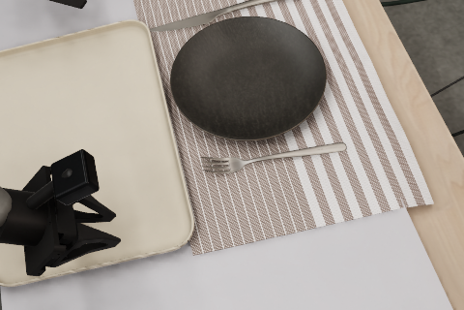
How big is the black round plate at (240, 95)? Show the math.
Actual span ≈ 21.0 cm
Edge pixels: (170, 78), (326, 78)
Span in pixels = 326 − 170 = 156 px
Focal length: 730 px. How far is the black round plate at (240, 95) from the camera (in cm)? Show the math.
Distance from the camera = focal length × actual span / span in pixels = 730 × 21.0 / 156 = 98.3 cm
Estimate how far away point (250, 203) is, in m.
0.911
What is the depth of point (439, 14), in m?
1.795
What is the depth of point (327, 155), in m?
0.931
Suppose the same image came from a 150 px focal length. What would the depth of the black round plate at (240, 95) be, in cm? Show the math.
Distance from the camera = focal length × actual span / span in pixels = 150 × 21.0 / 156 = 20.2 cm
